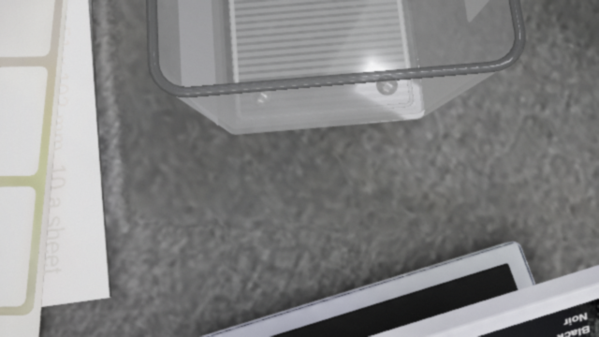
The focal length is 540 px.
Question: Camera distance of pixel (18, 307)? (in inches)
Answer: 8.1

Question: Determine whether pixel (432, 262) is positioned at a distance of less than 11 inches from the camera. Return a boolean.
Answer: True

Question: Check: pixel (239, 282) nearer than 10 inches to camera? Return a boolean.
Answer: True

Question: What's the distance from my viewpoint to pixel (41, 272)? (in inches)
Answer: 8.2

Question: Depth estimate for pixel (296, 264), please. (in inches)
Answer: 8.3

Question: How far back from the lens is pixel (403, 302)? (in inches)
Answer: 7.8

